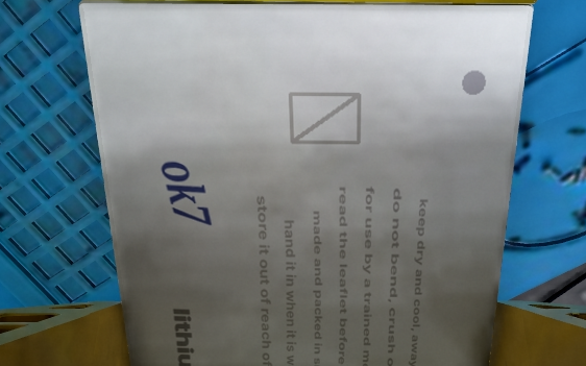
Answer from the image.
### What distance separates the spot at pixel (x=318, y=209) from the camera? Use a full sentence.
The range from the camera to the spot at pixel (x=318, y=209) is 4.3 inches.

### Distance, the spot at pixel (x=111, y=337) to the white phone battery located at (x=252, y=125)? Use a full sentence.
The direct distance between the spot at pixel (x=111, y=337) and the white phone battery located at (x=252, y=125) works out to 1.7 inches.

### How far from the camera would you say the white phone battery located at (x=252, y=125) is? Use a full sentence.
From where the picture was taken, the white phone battery located at (x=252, y=125) is about 4.0 inches away.

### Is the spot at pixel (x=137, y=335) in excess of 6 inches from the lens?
No.

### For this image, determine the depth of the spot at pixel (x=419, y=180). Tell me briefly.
The spot at pixel (x=419, y=180) sits 4.2 inches from the camera.

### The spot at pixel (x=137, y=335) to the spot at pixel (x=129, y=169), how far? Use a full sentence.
The segment joining the spot at pixel (x=137, y=335) and the spot at pixel (x=129, y=169) has a length of 1.3 inches.

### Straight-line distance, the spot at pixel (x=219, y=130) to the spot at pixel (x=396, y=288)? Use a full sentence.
In the real scene, the spot at pixel (x=219, y=130) and the spot at pixel (x=396, y=288) are separated by 1.6 inches, point to point.

